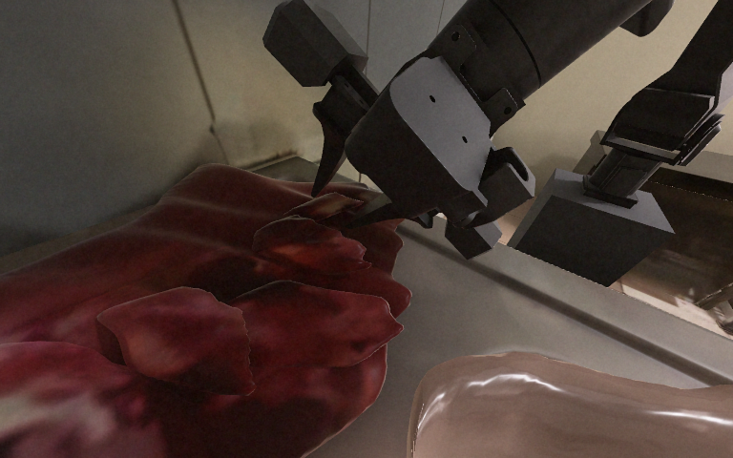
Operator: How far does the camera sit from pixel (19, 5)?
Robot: 15.8 centimeters
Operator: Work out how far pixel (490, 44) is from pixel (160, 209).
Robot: 27.9 centimeters
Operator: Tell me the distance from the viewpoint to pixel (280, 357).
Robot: 10.7 centimeters
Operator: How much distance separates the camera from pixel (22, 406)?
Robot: 7.3 centimeters
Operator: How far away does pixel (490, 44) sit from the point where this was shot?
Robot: 9.7 centimeters
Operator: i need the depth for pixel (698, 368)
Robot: 16.1 centimeters
